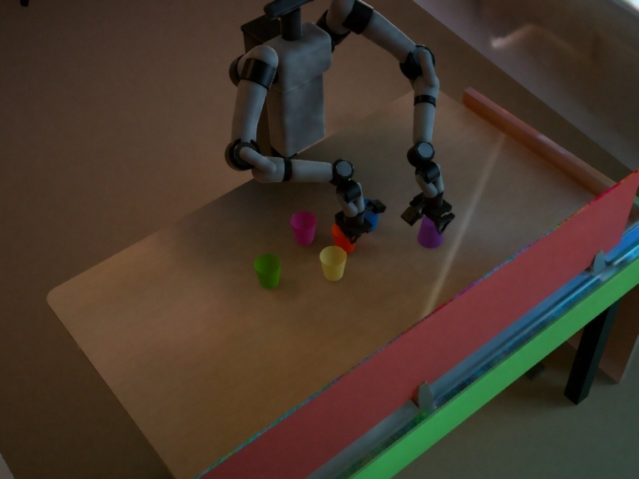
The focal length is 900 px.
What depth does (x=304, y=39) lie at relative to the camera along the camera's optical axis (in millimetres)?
2581

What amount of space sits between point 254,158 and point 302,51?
14.73 inches

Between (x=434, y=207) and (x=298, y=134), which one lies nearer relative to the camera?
(x=434, y=207)

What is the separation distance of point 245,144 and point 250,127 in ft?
0.156

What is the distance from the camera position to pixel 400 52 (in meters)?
2.612

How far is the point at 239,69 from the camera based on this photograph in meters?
2.543

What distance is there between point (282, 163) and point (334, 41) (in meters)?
0.457

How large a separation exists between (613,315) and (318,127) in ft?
3.634

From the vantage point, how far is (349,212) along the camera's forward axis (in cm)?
255.9

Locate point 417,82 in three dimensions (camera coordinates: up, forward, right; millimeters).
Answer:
(455, 2624, 284)

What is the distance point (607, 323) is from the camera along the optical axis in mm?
2876

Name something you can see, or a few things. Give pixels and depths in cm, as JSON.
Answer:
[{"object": "magenta plastic cup", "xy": [304, 224], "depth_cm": 278.4}, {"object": "yellow plastic cup", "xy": [329, 257], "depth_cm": 267.9}, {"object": "green plastic cup", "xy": [272, 263], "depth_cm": 266.1}]

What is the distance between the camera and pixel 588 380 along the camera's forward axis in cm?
312.1

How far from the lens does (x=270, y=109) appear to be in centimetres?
274.8

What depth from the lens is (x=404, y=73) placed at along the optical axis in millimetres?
2647

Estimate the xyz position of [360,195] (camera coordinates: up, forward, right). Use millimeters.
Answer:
(124, 2563, 117)

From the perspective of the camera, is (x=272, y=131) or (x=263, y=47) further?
(x=272, y=131)

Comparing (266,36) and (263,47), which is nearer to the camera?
(263,47)
